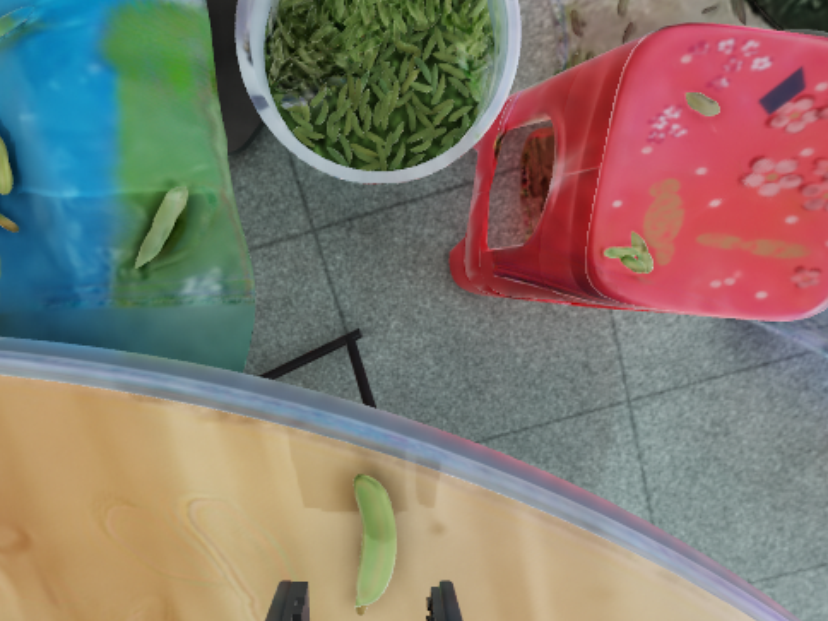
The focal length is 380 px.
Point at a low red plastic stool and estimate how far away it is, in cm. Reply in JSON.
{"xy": [782, 144], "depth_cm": 37.9}
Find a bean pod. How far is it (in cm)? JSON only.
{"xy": [377, 515], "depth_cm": 11.8}
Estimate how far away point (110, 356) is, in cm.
12.9
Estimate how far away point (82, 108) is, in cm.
18.9
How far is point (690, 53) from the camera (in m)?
0.363
